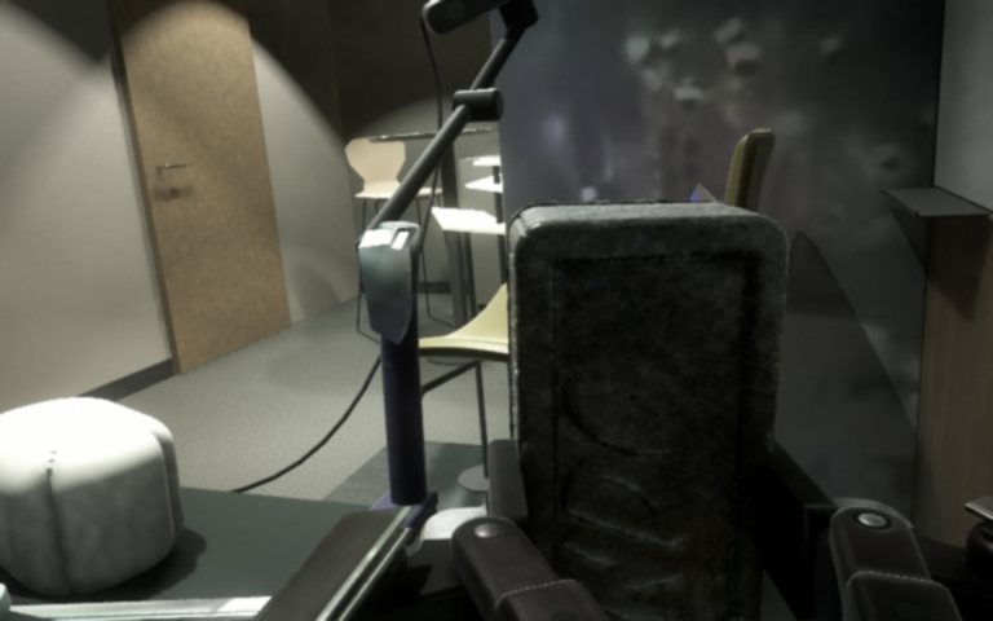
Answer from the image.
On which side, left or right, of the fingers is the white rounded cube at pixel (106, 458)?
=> left
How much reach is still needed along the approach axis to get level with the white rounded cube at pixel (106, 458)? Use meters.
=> 0.272
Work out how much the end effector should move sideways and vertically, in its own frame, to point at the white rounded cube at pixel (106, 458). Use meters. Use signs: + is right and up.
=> (-0.271, -0.126)
